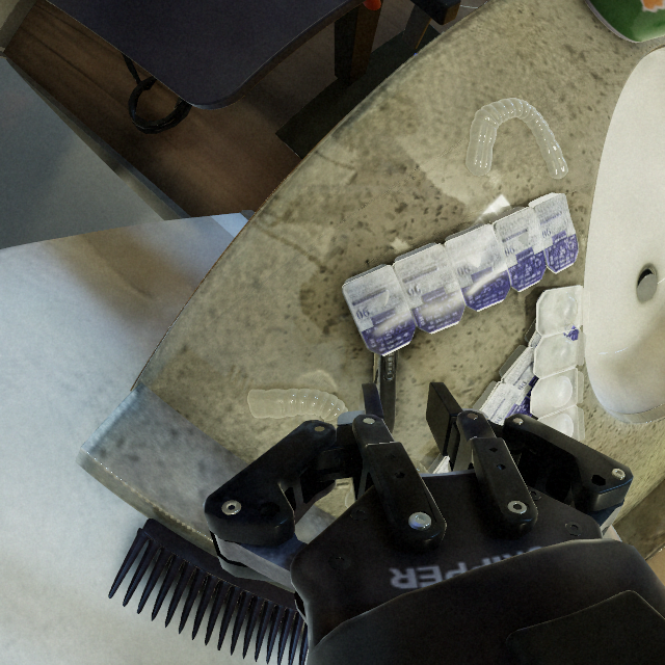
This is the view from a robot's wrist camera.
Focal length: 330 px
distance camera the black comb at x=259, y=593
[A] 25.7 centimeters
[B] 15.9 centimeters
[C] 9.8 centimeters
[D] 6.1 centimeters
B
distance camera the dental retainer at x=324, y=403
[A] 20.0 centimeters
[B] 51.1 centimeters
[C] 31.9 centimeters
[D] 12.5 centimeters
A
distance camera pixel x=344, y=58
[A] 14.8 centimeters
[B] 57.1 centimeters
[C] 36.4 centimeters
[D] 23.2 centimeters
B
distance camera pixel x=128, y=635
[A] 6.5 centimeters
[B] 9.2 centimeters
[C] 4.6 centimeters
B
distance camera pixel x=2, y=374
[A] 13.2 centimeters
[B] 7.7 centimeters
A
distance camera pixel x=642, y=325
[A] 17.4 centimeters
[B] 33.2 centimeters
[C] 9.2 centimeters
B
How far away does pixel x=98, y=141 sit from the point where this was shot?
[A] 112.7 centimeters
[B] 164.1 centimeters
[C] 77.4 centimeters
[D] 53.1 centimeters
C
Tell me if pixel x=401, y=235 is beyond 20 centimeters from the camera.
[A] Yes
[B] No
B
